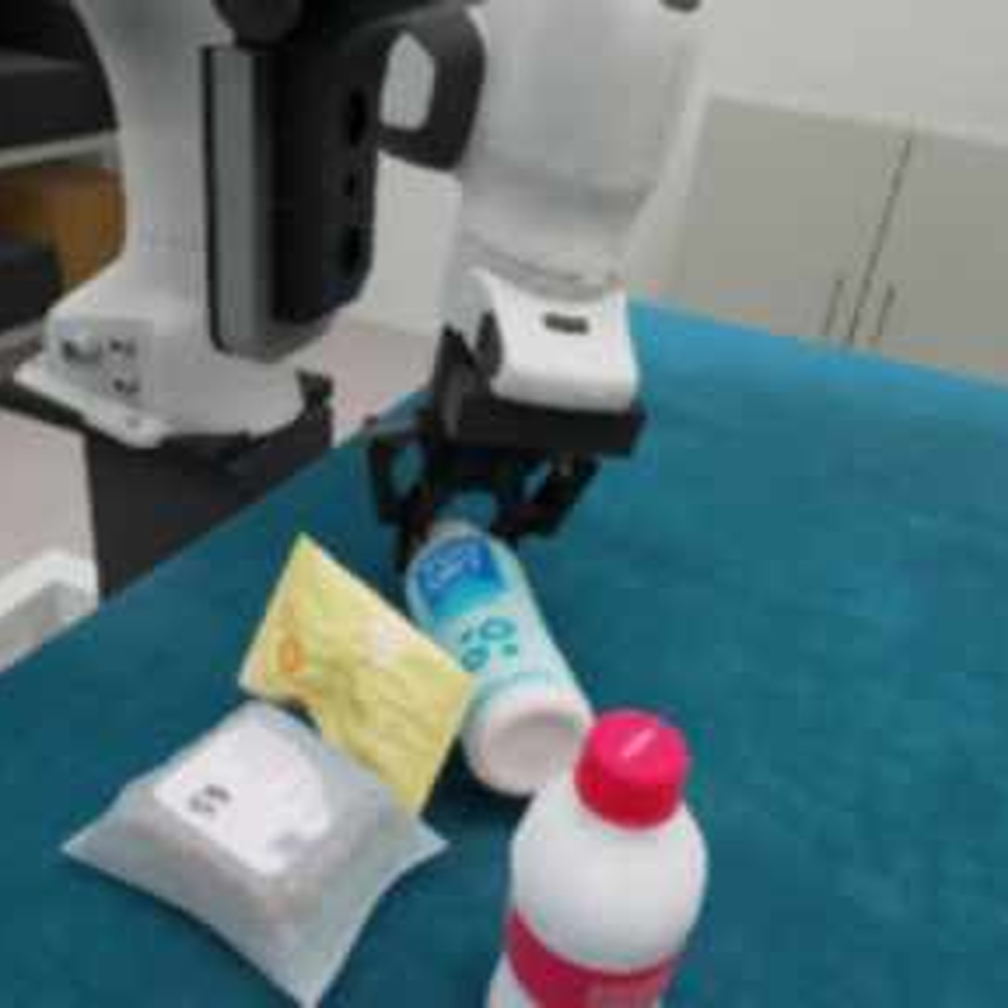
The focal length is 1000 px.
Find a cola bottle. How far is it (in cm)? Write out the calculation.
Pixel: (610, 936)
Opposite edges: (511, 885), (696, 916)
Size in pixels = √((696 − 511)² + (916 − 885)²) = 188 px
True size ≈ 5.7 cm
Depth = focal length × true size ÷ size in pixels = 1000 × 5.7 ÷ 188 = 30.3 cm
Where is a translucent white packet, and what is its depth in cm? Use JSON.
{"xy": [271, 890], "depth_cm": 37.4}
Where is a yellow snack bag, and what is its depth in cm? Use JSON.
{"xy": [362, 701], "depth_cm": 42.9}
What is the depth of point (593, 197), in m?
0.429
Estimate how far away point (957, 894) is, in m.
0.455
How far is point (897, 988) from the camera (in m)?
0.408
